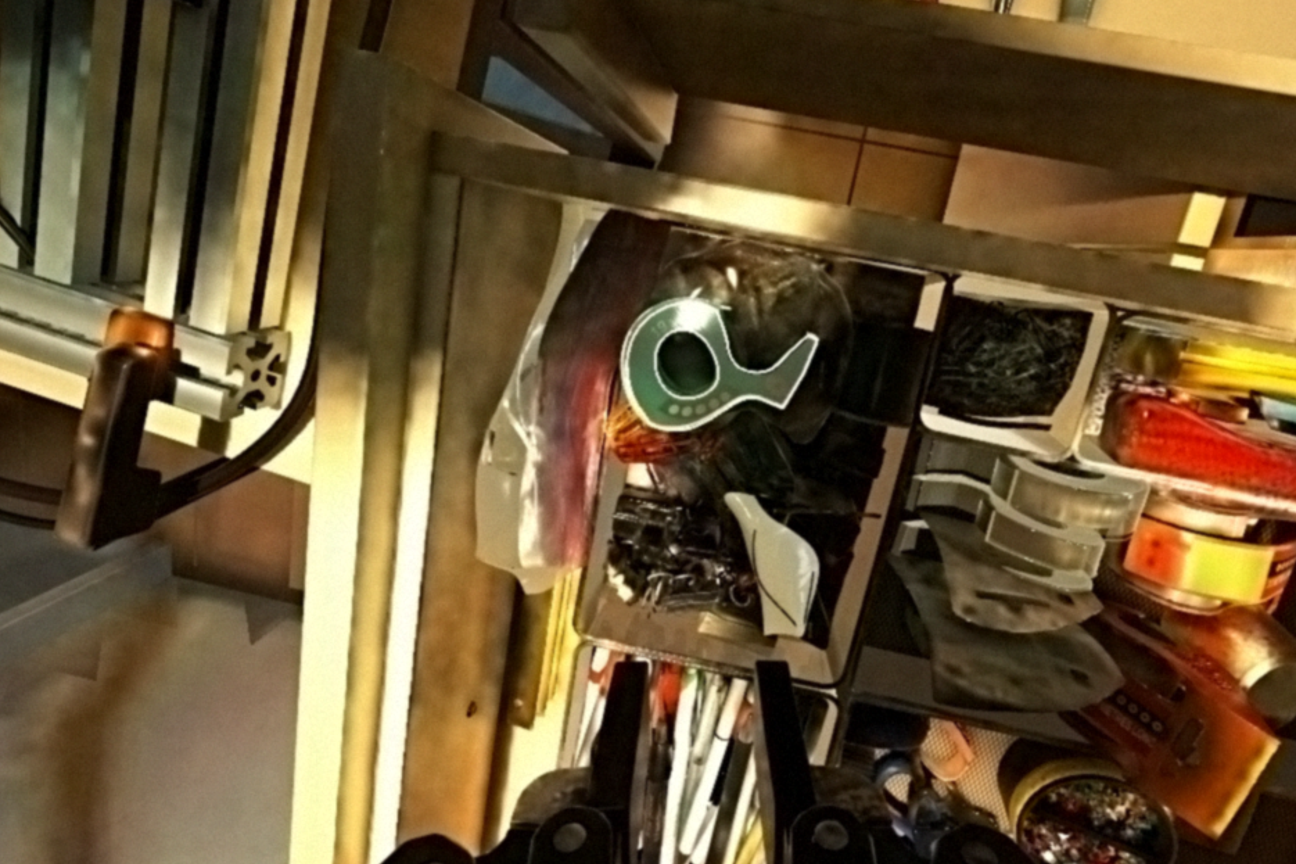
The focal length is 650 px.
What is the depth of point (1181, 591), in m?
0.306
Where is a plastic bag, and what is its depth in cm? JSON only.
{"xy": [584, 346], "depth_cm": 31.1}
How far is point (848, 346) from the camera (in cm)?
32.7
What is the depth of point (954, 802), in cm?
40.4
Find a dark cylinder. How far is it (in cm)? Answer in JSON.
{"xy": [878, 376], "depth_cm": 30.4}
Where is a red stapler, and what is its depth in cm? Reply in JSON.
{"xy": [1181, 437], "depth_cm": 30.6}
